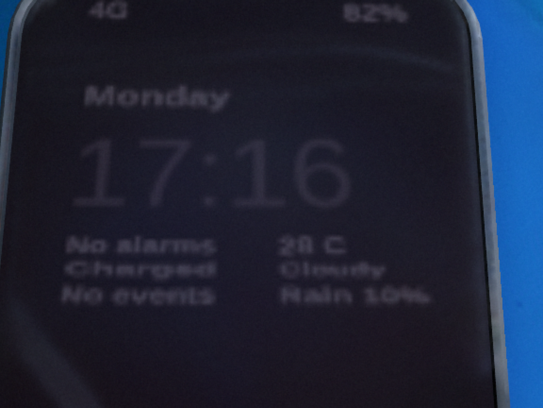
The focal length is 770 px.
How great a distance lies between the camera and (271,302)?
0.362 ft

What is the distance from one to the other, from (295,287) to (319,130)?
2.4 centimetres

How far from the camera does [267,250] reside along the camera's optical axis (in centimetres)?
11.2

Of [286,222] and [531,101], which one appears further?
[531,101]

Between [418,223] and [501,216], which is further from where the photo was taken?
[501,216]

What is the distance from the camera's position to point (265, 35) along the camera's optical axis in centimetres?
12.1

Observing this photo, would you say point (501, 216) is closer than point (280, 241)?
No

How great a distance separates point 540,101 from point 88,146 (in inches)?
3.92

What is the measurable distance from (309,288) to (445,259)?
2.0cm

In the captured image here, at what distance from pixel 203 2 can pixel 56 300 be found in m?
0.051

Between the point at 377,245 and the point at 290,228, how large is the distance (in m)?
0.013

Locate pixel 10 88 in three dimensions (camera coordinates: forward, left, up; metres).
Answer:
(0.117, 0.040, 0.018)

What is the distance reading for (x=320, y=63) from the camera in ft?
0.394

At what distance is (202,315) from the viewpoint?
0.110 metres

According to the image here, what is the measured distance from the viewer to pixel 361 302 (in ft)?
0.363

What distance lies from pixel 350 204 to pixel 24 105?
52 mm

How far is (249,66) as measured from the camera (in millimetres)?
120

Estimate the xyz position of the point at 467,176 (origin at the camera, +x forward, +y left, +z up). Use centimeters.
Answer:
(11.6, -2.9, 0.4)

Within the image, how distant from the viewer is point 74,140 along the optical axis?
0.116 meters

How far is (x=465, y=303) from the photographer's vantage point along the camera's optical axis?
11.1 cm

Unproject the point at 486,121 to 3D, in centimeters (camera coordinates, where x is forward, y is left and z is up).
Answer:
(11.8, -3.3, 1.3)
